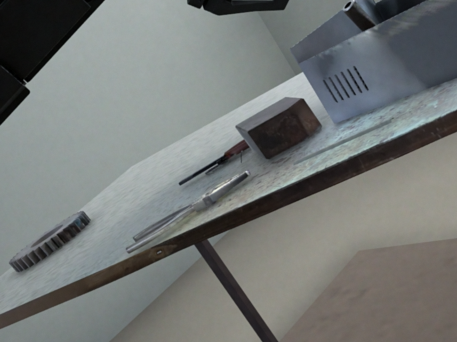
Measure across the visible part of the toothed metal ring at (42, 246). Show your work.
Actual span ~ 13.6 cm
Endpoints: (12, 267), (87, 215)
Span in the image = sqrt((87 - 12)**2 + (267 - 215)**2) = 91 px
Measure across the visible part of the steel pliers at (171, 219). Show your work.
Actual span ~ 14.9 cm
Endpoints: (125, 248), (250, 172)
Span in the image = sqrt((250 - 125)**2 + (248 - 172)**2) = 146 px
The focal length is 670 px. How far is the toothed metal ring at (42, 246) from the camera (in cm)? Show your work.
Distance from the camera = focal length * actual span / span in the image = 670 * 13.6 / 91 = 100.1 cm
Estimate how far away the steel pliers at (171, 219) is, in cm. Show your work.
Distance from the camera = focal length * actual span / span in the image = 670 * 14.9 / 146 = 68.4 cm
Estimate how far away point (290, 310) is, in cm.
236.4
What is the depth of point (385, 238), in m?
2.437
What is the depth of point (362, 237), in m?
2.561
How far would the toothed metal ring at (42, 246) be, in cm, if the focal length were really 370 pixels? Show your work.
Distance from the camera = focal length * actual span / span in the image = 370 * 13.6 / 91 = 55.3 cm
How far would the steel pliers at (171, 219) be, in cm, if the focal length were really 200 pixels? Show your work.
Distance from the camera = focal length * actual span / span in the image = 200 * 14.9 / 146 = 20.4 cm
